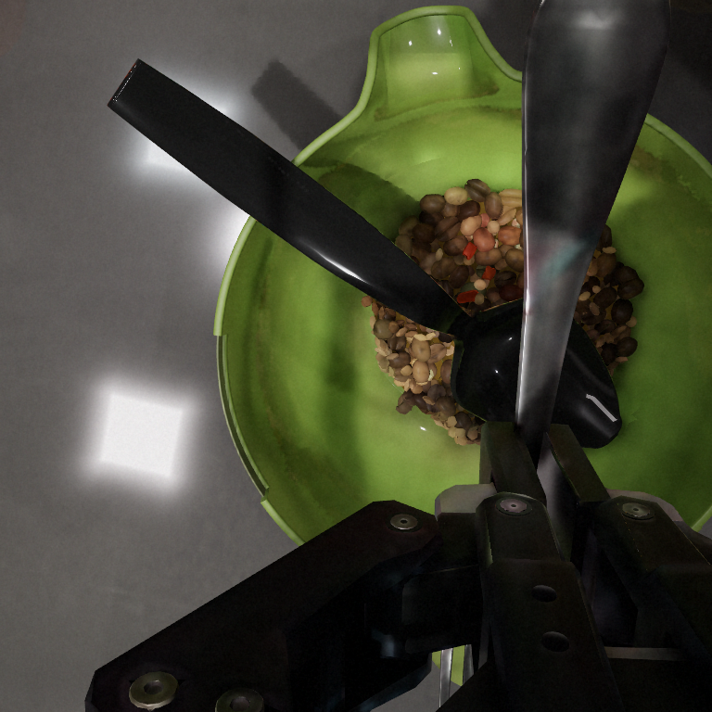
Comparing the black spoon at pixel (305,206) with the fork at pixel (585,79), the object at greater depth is the black spoon.
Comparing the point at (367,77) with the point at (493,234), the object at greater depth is the point at (493,234).
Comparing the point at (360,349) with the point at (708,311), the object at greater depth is the point at (360,349).
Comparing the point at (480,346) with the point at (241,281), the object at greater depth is the point at (480,346).
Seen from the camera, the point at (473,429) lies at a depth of 33.7 cm.
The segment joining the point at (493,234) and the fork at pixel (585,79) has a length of 20.3 cm.
